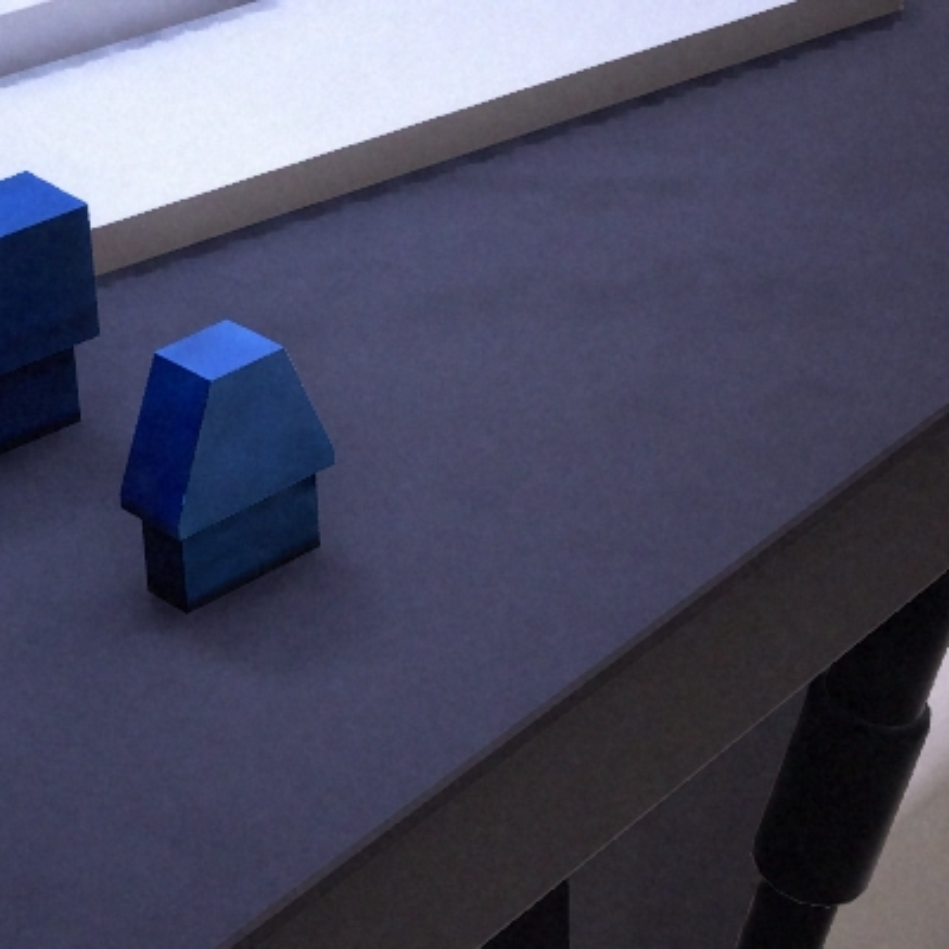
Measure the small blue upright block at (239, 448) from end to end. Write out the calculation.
Actual span ≈ 2.2 cm
Endpoints: (122, 507), (315, 411)
Span in pixels = √((315 − 122)² + (507 − 411)²) = 216 px
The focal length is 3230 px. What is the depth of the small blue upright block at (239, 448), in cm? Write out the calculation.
Distance from the camera = focal length × actual span ÷ span in pixels = 3230 × 2.2 ÷ 216 = 32.9 cm
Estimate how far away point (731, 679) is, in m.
0.34
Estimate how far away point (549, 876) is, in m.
0.32
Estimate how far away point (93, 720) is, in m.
0.31
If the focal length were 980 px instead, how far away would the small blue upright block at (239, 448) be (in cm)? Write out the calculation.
Distance from the camera = focal length × actual span ÷ span in pixels = 980 × 2.2 ÷ 216 = 10.0 cm
